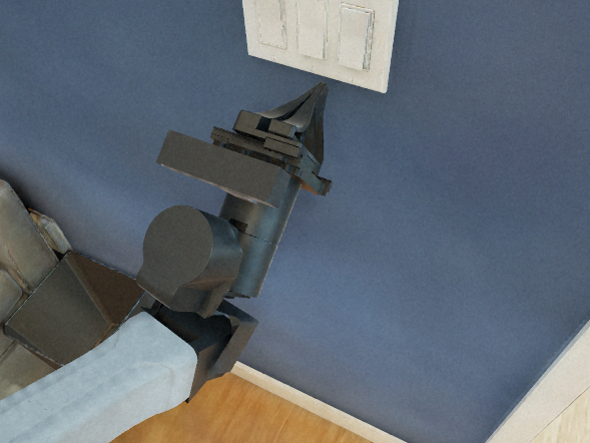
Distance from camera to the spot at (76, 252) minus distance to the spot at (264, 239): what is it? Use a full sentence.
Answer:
Relative to the camera, the spot at (76, 252) is deeper than the spot at (264, 239) by 94.8 centimetres.
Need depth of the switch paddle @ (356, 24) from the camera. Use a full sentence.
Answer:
Relative to the camera, the switch paddle @ (356, 24) sits at a depth of 49.5 centimetres.
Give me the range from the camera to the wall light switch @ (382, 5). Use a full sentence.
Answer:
As far as I can tell, the wall light switch @ (382, 5) is 47.1 centimetres from the camera.
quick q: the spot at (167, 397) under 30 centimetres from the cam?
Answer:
Nope
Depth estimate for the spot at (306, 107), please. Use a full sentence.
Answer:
The spot at (306, 107) appears at a camera distance of 46.0 centimetres.
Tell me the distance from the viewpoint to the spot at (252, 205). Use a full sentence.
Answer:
The photo places the spot at (252, 205) at a depth of 42.4 centimetres.
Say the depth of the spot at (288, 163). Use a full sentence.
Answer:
The camera is separated from the spot at (288, 163) by 40.5 centimetres.
